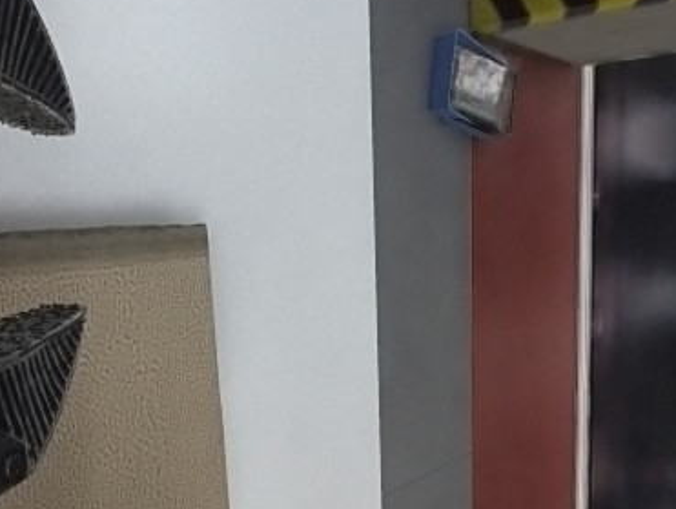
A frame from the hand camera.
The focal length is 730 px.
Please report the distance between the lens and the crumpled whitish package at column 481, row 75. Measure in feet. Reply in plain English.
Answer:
By my estimate, the crumpled whitish package at column 481, row 75 is 6.4 feet from the camera.
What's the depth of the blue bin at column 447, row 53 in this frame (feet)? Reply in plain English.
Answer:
By my estimate, the blue bin at column 447, row 53 is 6.2 feet from the camera.
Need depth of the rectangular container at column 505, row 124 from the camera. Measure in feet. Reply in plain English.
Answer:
The photo places the rectangular container at column 505, row 124 at a depth of 6.5 feet.
